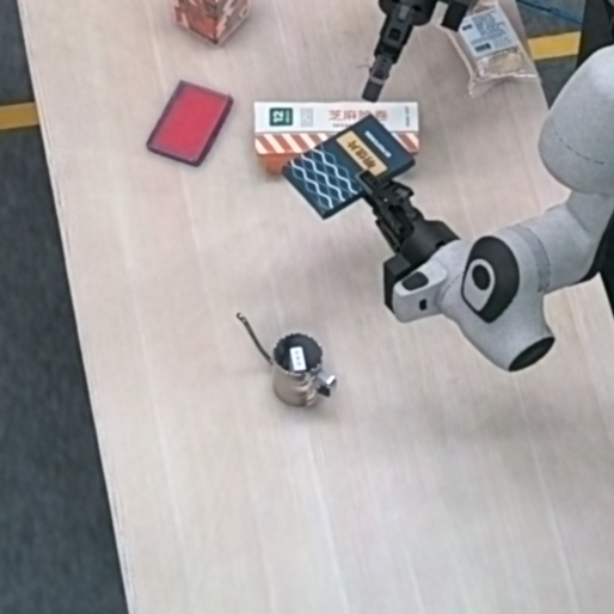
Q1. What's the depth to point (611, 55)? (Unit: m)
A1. 3.26

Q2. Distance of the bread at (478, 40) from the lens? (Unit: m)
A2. 4.02

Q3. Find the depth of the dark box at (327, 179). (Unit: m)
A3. 3.71

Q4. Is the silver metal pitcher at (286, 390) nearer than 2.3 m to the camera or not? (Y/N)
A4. N

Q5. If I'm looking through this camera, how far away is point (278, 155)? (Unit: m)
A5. 3.92

